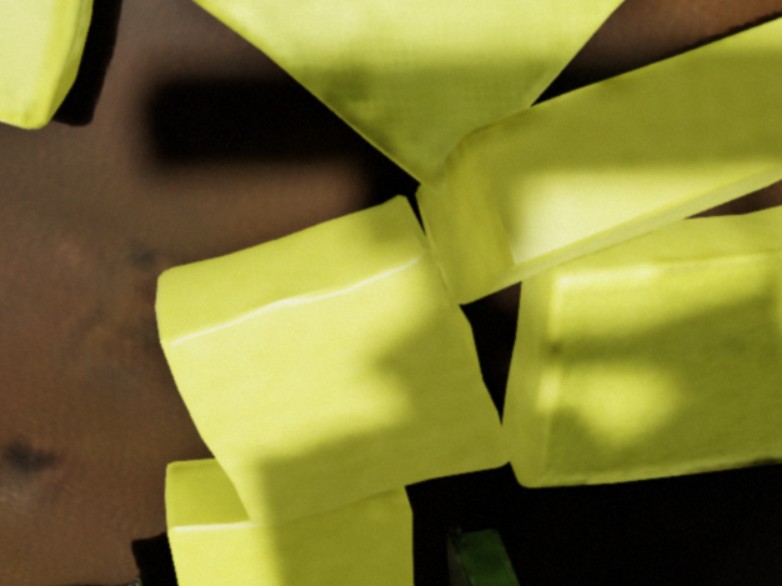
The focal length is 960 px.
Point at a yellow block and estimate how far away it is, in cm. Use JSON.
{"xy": [317, 320], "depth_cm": 13.2}
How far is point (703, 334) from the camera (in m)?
0.14
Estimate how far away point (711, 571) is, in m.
0.19
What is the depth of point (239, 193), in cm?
14.0
